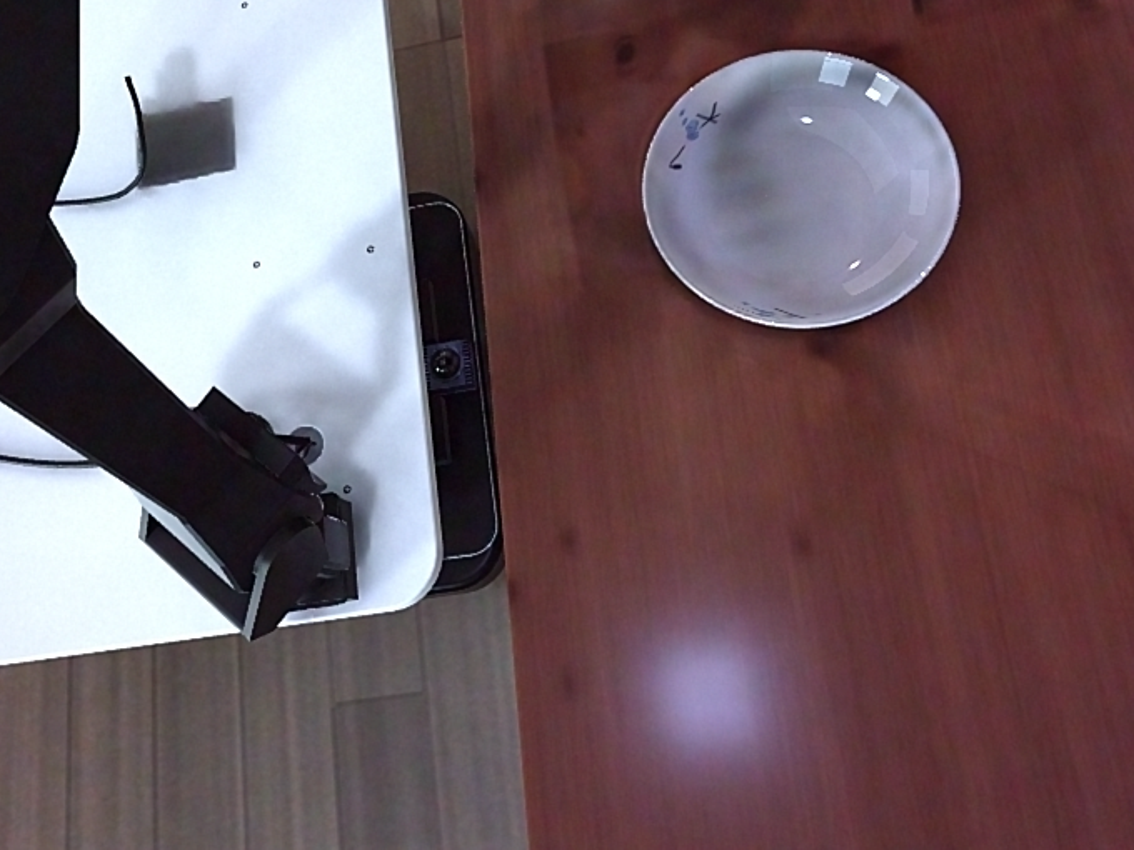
How far into the scene is the white bowl at column 789, row 215, counting from the camera? A rough figure will do. Don't use digits. Answer: Fifty-seven centimetres
Hey, how wide's the white bowl at column 789, row 215? A rough figure will do. Don't use digits. Answer: Eighteen centimetres
